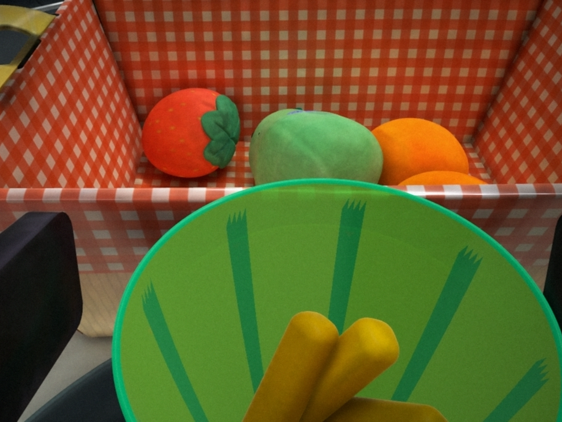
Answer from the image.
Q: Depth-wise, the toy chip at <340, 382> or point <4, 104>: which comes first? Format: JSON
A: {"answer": "toy chip at <340, 382>"}
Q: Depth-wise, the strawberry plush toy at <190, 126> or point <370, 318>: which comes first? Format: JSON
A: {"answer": "point <370, 318>"}
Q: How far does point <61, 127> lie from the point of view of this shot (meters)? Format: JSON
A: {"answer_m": 0.223}
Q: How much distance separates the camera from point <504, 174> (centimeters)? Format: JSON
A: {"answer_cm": 29.1}
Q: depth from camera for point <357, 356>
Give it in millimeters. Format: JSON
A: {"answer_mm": 128}
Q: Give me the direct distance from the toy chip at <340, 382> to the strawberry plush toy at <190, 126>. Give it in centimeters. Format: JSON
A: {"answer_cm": 17.5}
